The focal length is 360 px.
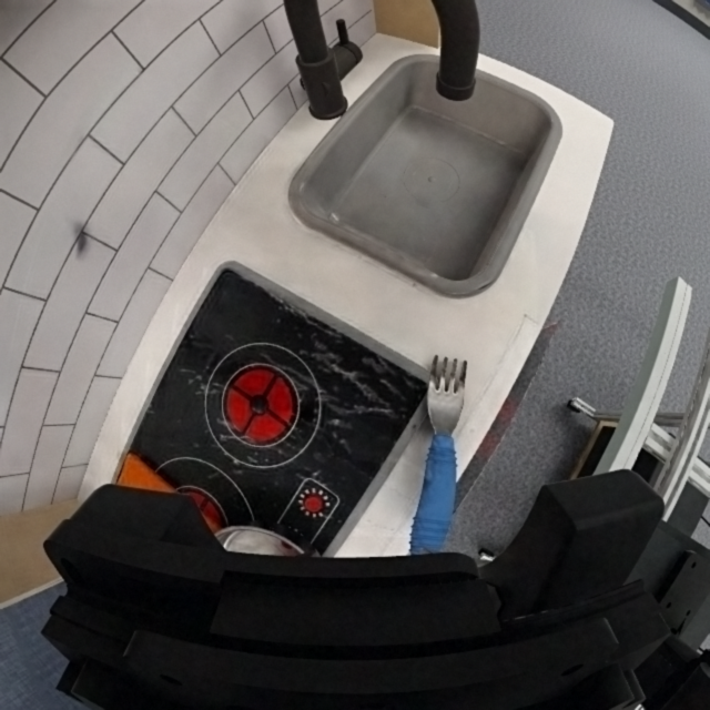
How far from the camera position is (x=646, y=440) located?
0.23 metres

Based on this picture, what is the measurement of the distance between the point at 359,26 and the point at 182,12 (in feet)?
0.73

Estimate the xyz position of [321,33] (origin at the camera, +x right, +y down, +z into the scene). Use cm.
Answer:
(-2.5, -23.8, 19.1)

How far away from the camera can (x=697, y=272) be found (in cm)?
79.6

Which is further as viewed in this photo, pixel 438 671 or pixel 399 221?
pixel 399 221

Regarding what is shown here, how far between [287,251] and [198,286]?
81mm

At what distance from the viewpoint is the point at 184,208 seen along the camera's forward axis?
0.799ft

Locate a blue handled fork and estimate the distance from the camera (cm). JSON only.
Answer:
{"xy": [432, 517], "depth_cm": 19.4}

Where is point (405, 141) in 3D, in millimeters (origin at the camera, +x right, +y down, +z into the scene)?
(54, -229, 337)

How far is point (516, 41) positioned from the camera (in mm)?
973

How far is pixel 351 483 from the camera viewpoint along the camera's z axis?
0.24 metres

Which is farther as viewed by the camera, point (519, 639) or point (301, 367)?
point (301, 367)

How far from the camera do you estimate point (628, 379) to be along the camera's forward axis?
0.80 metres

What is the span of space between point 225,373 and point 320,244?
0.396 feet

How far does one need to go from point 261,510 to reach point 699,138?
1979mm

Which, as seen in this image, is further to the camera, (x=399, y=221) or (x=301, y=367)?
(x=399, y=221)

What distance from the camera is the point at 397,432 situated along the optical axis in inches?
9.38

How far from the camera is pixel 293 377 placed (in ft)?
0.82
